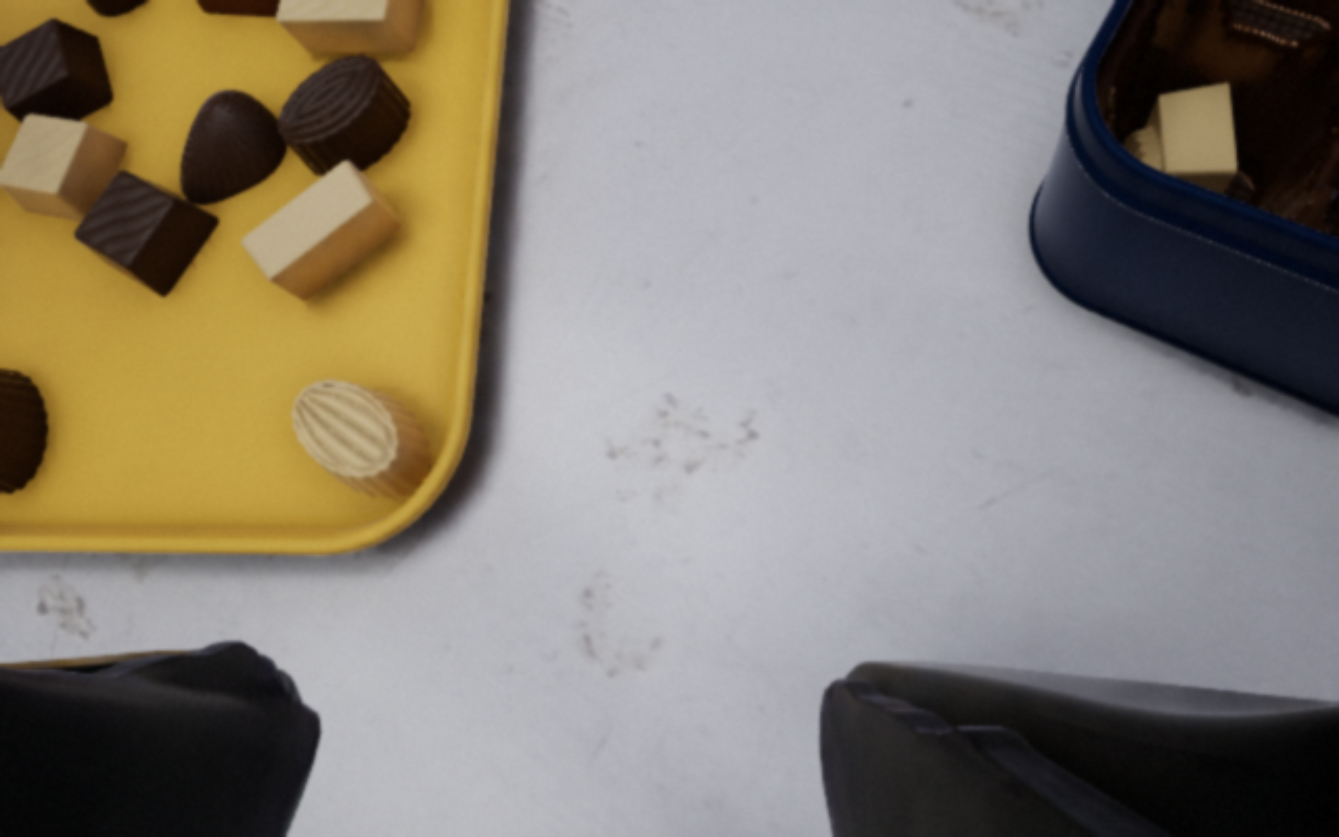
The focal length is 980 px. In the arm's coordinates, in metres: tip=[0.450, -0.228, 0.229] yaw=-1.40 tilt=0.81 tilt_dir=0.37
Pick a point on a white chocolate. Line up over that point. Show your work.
White chocolate: at (381, 442)
Spot straight below the gripper: (744, 667)
Gap right in the picture ≈ -0.084 m
Gap up in the picture ≈ 0.052 m
Picture right, in the arm's axes = (cos(yaw), sin(yaw)) = (cos(-1.40), sin(-1.40)) = (0.170, -0.985)
Picture up, in the arm's axes = (-sin(yaw), cos(yaw)) = (0.985, 0.170)
Move = gap right × picture right + gap up × picture up = -0.084 × (0.170, -0.985) + 0.052 × (0.985, 0.170) = (0.037, 0.092) m
New position = tip + move = (0.450, -0.228) + (0.037, 0.092) = (0.487, -0.136) m
Length of the move = √(0.037² + 0.092²) = 0.099 m
Lined up before moving (within 0.02 m)? 0.099 ≥ 0.02, so no
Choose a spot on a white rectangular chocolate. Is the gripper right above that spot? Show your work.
White rectangular chocolate: at (289, 247)
Spot straight below the gripper: (744, 667)
Gap right in the picture ≈ -0.113 m
Gap up in the picture ≈ 0.105 m
Picture right, in the arm's axes = (cos(yaw), sin(yaw)) = (cos(-1.40), sin(-1.40)) = (0.170, -0.985)
Picture up, in the arm's axes = (-sin(yaw), cos(yaw)) = (0.985, 0.170)
Move = gap right × picture right + gap up × picture up = -0.113 × (0.170, -0.985) + 0.105 × (0.985, 0.170) = (0.084, 0.129) m
New position = tip + move = (0.450, -0.228) + (0.084, 0.129) = (0.534, -0.099) m
Length of the move = √(0.084² + 0.129²) = 0.154 m
Lined up (within 0.02 m)? 0.154 ≥ 0.02, so no
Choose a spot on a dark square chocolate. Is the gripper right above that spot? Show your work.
Dark square chocolate: at (137, 229)
Spot straight below the gripper: (744, 667)
Gap right in the picture ≈ -0.163 m
Gap up in the picture ≈ 0.117 m
Picture right, in the arm's axes = (cos(yaw), sin(yaw)) = (cos(-1.40), sin(-1.40)) = (0.170, -0.985)
Picture up, in the arm's axes = (-sin(yaw), cos(yaw)) = (0.985, 0.170)
Move = gap right × picture right + gap up × picture up = -0.163 × (0.170, -0.985) + 0.117 × (0.985, 0.170) = (0.088, 0.180) m
New position = tip + move = (0.450, -0.228) + (0.088, 0.180) = (0.538, -0.048) m
Length of the move = √(0.088² + 0.180²) = 0.200 m
Lined up (within 0.02 m)? 0.200 ≥ 0.02, so no
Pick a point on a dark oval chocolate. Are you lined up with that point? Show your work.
Dark oval chocolate: at (337, 111)
Spot straight below the gripper: (744, 667)
Gap right in the picture ≈ -0.104 m
Gap up in the picture ≈ 0.144 m
Picture right, in the arm's axes = (cos(yaw), sin(yaw)) = (cos(-1.40), sin(-1.40)) = (0.170, -0.985)
Picture up, in the arm's axes = (-sin(yaw), cos(yaw)) = (0.985, 0.170)
Move = gap right × picture right + gap up × picture up = -0.104 × (0.170, -0.985) + 0.144 × (0.985, 0.170) = (0.124, 0.127) m
New position = tip + move = (0.450, -0.228) + (0.124, 0.127) = (0.574, -0.101) m
Length of the move = √(0.124² + 0.127²) = 0.177 m
Lined up (within 0.02 m)? 0.177 ≥ 0.02, so no
